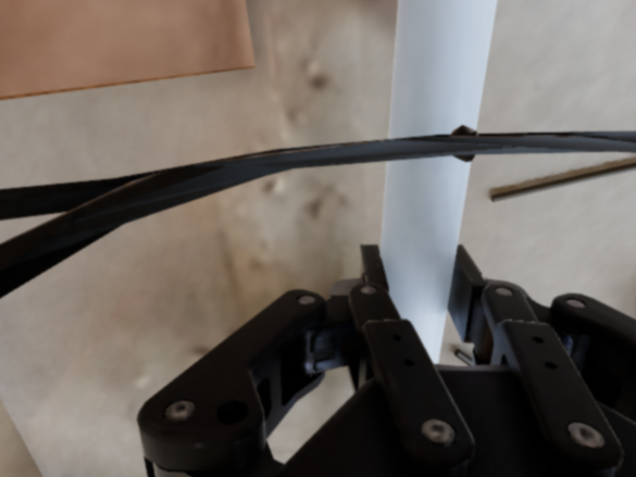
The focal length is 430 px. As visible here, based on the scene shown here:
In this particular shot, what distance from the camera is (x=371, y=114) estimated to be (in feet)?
0.67

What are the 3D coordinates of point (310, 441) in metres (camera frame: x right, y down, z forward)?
(-0.001, 0.038, 0.080)

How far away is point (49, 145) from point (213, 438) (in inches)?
7.73

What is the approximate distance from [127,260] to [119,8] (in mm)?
159

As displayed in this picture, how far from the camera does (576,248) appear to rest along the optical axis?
0.741 ft

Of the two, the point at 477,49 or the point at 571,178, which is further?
the point at 571,178

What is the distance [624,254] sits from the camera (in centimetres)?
22.6

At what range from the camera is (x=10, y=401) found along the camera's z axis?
11.00 inches

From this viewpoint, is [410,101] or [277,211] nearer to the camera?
[410,101]

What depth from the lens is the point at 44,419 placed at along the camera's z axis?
28.4cm

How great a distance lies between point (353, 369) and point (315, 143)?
0.392 feet

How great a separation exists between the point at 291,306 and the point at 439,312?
0.06 m

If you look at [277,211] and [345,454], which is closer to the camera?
[345,454]

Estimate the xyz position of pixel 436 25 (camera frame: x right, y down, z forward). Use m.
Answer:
(0.031, -0.056, 0.110)

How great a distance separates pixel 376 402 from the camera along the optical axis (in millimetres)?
88

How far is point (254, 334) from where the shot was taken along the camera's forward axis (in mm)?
106

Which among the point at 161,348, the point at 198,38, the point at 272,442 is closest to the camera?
the point at 198,38

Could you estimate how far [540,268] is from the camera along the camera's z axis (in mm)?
231

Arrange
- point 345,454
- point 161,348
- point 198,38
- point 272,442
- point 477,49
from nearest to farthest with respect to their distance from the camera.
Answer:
1. point 345,454
2. point 477,49
3. point 198,38
4. point 161,348
5. point 272,442

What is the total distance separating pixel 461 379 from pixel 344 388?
0.18 metres

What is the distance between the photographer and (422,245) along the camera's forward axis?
13.8 cm

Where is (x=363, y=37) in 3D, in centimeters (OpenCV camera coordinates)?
(2.1, -9.1, 19.1)

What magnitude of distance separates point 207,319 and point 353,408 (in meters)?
0.18
